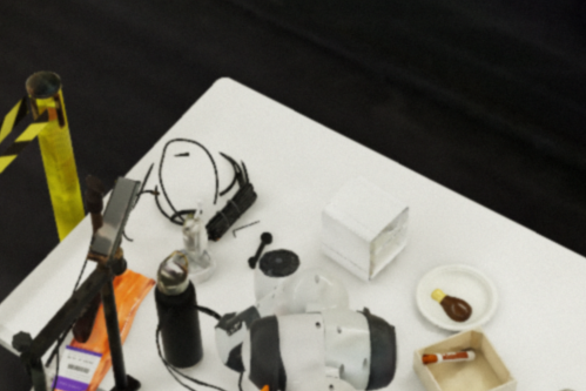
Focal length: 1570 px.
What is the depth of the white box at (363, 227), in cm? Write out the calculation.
Actual span: about 17.5 cm
Opposite edges: (339, 264), (388, 191)
Span in the image = sqrt((388 - 339)^2 + (264 - 191)^2) = 88 px
Distance = focal length * actual span / span in the image = 1570 * 17.5 / 88 = 312.2 cm
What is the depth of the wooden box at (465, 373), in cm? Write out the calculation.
Actual span: about 14.7 cm
Opposite edges: (425, 389), (503, 359)
Span in the image = sqrt((503 - 425)^2 + (389 - 359)^2) = 84 px
Distance = focal length * actual span / span in the image = 1570 * 14.7 / 84 = 274.8 cm
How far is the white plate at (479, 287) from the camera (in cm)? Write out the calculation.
Actual span: about 15.3 cm
Opposite edges: (415, 297), (499, 297)
Span in the image = 499 - 415 = 84 px
Distance = focal length * actual span / span in the image = 1570 * 15.3 / 84 = 286.0 cm
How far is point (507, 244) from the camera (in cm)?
300.7
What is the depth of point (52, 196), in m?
3.282
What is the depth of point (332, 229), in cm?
294.7
